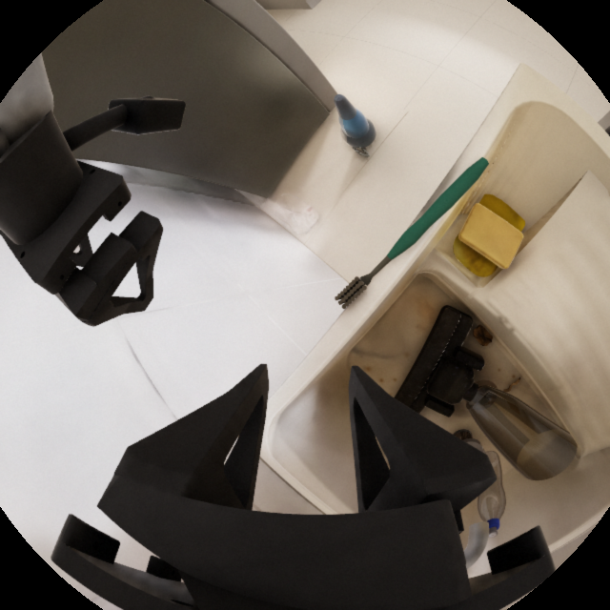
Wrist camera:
Tell me the depth offset from the yellow scrubber at pixel (466,254) to the crumpled wrapper at pixel (285,213). Answer in cm. Answer: 93.5
Estimate how far from the lens the black vacuum floor nozzle at pixel (443,353) is. Answer in cm. Answer: 40.7
Give me the range from the camera to the surface at (561,412). Answer in cm. Answer: 22.4
The large grey appliance at pixel (255,27) is it farther from camera than the surface at (258,223)? Answer yes or no. Answer: no
how far apart the large grey appliance at pixel (255,27) and the yellow scrubber at pixel (466,254)
Answer in cm. Answer: 90.1
the surface at (35,264) vs the smoky clear vacuum attachment at pixel (495,411), which is further away Answer: smoky clear vacuum attachment at pixel (495,411)
Now determine: the surface at (367,295) or the surface at (277,228), which is farther from the camera? Answer: surface at (277,228)
Can you tell how far the surface at (127,83) is from the camera? Answer in cm. Answer: 36.0
